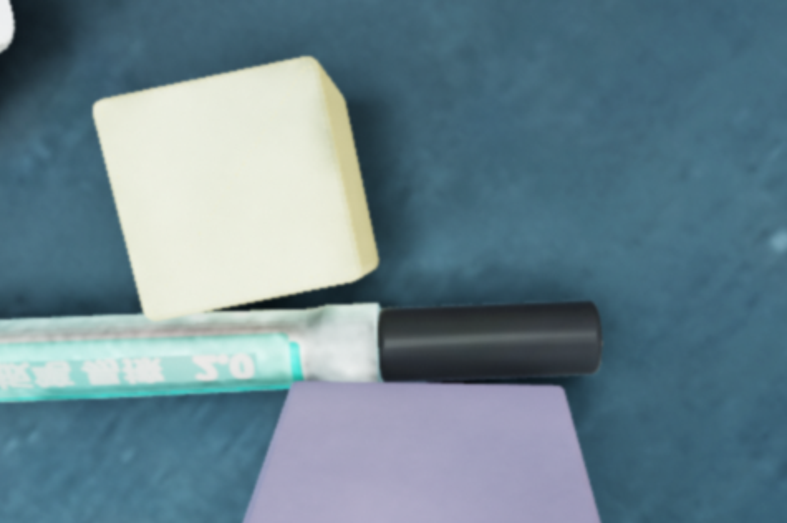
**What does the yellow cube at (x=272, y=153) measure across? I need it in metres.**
That'd be about 0.040 m.

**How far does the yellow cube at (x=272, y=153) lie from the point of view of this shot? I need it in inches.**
Looks like 4.5 in.

